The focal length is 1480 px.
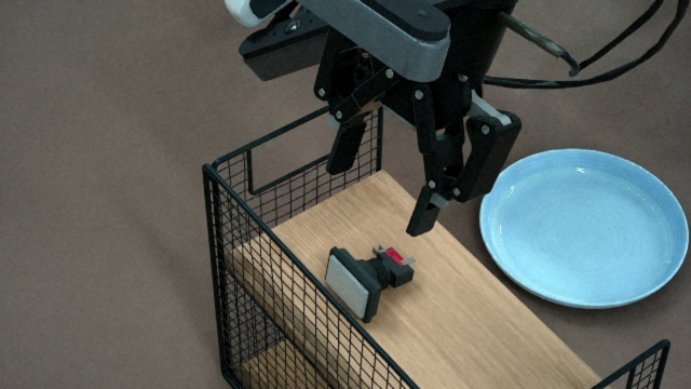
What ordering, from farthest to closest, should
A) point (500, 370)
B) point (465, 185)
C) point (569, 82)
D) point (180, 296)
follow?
point (180, 296) → point (500, 370) → point (569, 82) → point (465, 185)

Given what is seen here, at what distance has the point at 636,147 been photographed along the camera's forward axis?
55.96 inches

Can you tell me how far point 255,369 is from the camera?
3.998 ft

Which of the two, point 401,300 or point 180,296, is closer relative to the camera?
point 401,300

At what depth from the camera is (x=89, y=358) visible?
124.5 centimetres

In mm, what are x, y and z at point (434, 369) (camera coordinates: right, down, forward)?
(63, 123, 1045)

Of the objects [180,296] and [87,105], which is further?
[87,105]

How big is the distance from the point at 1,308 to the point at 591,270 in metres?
0.515

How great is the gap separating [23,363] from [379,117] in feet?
1.222

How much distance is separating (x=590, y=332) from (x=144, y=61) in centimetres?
53.2

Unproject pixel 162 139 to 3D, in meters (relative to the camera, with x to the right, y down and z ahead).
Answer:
(-0.175, -0.052, 1.420)

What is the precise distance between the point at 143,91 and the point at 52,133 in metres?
0.101

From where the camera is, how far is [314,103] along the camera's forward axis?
4.778 ft

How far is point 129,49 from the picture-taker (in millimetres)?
1506

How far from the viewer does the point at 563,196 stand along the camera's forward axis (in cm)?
137.1

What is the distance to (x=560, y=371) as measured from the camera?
1045mm

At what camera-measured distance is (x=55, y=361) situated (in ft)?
4.077
